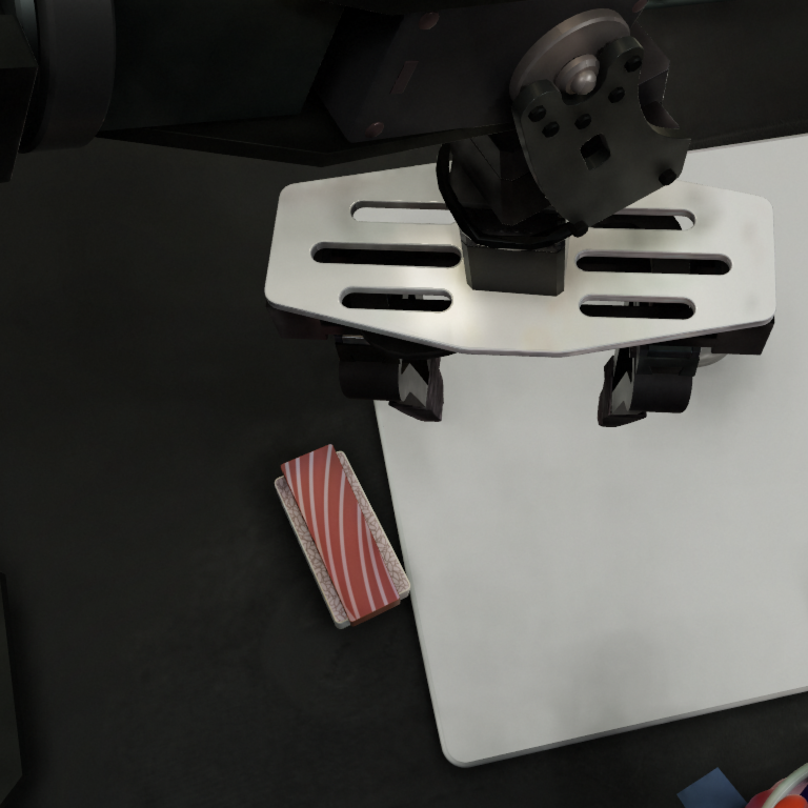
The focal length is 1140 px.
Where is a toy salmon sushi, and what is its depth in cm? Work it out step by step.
Position in the image: (314, 499)
Edges: (305, 454), (376, 615)
Size in pixels = √((376 − 305)² + (615 − 454)²) = 176 px
Physical size ≈ 7.7 cm
Distance = focal length × physical size / size in pixels = 1140 × 7.7 / 176 = 49.9 cm
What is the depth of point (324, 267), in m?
0.34
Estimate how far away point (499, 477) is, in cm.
53.0
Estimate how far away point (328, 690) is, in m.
0.50
